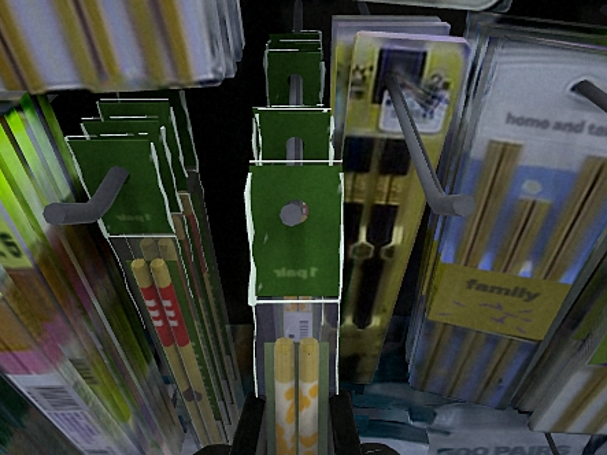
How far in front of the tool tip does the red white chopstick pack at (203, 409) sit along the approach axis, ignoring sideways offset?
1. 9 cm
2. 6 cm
1.
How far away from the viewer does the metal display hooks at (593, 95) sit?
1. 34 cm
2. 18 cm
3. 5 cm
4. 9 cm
2.
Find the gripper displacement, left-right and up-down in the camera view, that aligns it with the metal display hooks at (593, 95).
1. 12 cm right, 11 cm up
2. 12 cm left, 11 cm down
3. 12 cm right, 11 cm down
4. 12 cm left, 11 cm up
1.
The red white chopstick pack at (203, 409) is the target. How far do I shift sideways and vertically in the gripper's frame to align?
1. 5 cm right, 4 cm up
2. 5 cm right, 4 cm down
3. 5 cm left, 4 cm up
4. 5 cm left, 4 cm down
4.
